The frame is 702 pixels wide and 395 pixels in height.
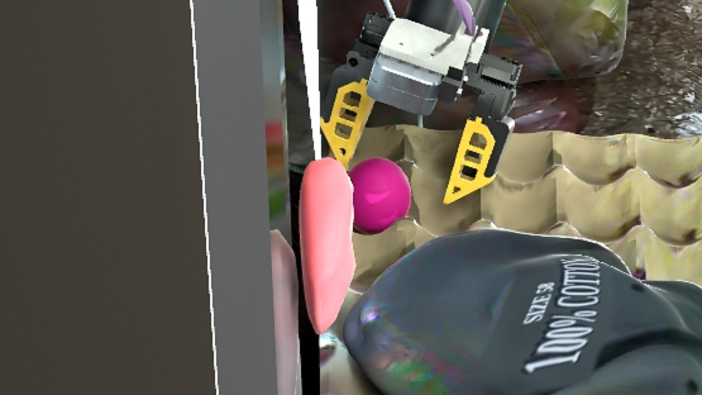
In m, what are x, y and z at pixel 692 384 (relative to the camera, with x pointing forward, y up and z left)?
(2.065, -0.109, -0.200)

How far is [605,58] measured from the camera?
2.439 metres

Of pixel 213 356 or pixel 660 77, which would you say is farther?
pixel 660 77

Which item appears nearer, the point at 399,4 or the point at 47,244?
the point at 47,244

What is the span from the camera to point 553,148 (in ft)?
7.405

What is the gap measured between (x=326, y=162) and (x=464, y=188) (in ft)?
0.677

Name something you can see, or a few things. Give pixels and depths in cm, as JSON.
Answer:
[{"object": "grey cap", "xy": [586, 379], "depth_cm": 206.6}]

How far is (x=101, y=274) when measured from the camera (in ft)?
2.904

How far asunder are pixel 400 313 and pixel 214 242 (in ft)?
3.770

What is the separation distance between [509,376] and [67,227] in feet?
4.022

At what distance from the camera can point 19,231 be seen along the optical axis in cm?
87.1

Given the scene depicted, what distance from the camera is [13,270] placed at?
2.893 ft

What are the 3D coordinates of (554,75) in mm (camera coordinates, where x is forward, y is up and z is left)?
(2428, 84, -140)

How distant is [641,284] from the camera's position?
6.950 feet

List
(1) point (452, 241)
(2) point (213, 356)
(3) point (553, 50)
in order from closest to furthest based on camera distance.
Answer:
(2) point (213, 356) → (1) point (452, 241) → (3) point (553, 50)

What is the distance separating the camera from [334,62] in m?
2.513

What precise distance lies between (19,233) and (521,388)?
122.2cm

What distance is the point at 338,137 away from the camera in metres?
2.197
